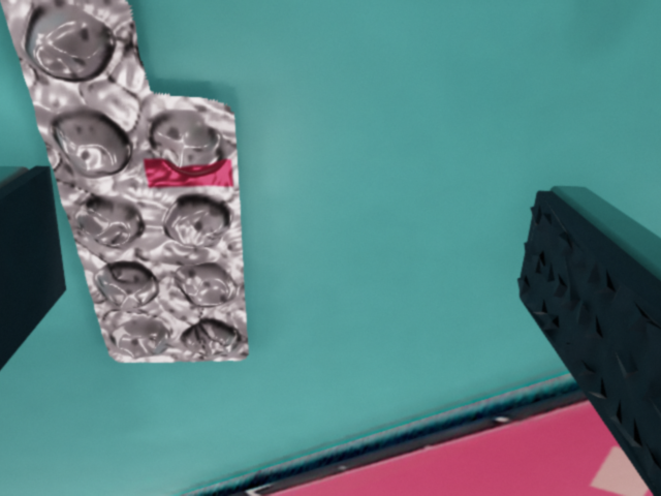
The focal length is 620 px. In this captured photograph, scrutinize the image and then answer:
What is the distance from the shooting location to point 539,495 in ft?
0.702

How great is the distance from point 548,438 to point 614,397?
0.432 feet

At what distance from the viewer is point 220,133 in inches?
4.64

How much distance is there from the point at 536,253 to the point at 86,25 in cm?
8.0

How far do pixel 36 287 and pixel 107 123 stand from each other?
4.0 cm

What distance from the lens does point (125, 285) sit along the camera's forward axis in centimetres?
14.1

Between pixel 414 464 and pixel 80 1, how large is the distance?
0.527 ft

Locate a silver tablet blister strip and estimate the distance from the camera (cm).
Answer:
(95, 113), 11.4 cm

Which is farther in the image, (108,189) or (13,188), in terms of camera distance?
(108,189)

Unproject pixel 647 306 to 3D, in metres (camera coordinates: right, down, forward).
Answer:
(0.032, 0.006, 0.062)

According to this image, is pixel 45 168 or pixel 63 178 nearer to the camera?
pixel 45 168

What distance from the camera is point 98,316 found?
0.151m

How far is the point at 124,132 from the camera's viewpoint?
0.385 feet

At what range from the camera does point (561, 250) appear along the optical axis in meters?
0.082

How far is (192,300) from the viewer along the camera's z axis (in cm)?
14.8

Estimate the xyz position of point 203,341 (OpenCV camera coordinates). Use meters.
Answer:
(-0.032, 0.023, 0.156)

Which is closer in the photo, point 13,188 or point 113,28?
point 13,188

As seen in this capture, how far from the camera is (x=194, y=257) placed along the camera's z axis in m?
0.139
